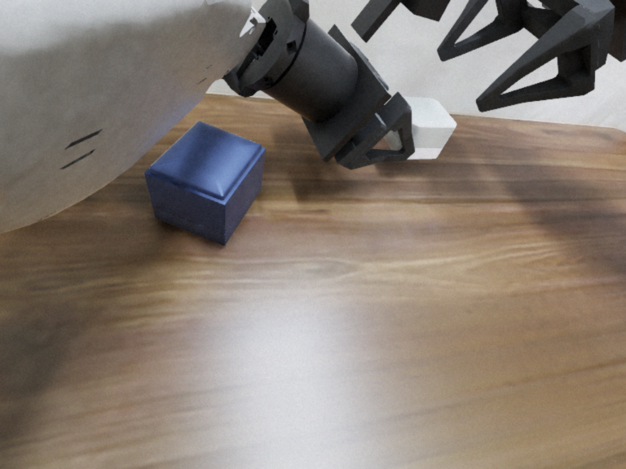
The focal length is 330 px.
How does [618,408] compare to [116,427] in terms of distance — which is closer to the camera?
[116,427]

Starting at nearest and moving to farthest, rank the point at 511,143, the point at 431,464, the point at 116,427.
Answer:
the point at 116,427
the point at 431,464
the point at 511,143

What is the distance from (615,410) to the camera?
236 mm

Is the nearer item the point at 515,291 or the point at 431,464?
the point at 431,464

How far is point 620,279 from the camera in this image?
1.054ft

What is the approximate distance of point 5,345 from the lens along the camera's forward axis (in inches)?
7.20

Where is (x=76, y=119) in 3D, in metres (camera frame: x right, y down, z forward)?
(-0.057, -0.028, 0.081)

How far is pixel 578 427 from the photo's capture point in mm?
223

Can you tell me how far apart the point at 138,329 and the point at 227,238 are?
0.083 m

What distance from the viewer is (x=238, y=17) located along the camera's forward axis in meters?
0.134

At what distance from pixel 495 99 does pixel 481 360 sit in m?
0.201

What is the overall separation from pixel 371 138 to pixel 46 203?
209 millimetres

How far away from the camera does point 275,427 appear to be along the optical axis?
7.34 inches

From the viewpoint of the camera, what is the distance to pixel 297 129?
0.358 metres

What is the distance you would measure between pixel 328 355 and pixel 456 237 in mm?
172

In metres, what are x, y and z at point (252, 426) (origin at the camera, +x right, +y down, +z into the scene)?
(-0.034, 0.106, 0.184)

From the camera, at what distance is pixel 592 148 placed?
47.9 cm
